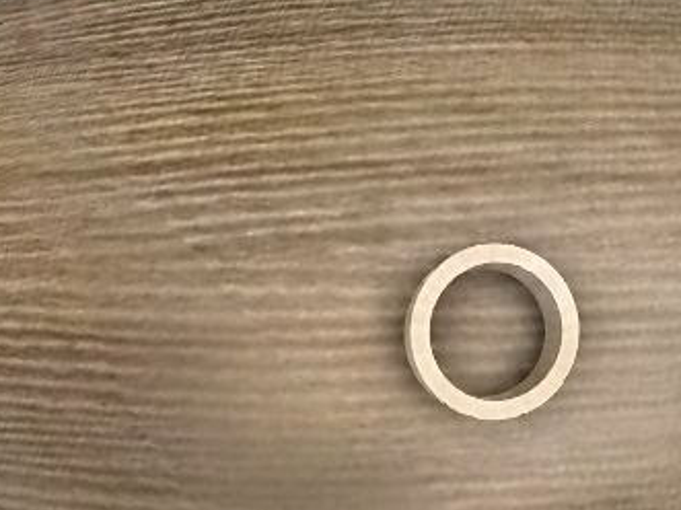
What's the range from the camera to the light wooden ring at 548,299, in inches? 6.0 in, roughly.
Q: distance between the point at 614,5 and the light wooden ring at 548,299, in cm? It's about 9.5 cm.
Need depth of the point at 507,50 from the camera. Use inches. It's roughly 6.8 in from the lens.
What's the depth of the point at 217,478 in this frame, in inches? It's about 6.2 in away.
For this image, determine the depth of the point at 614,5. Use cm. Estimated at 17.5 cm.
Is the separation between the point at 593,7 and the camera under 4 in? No.
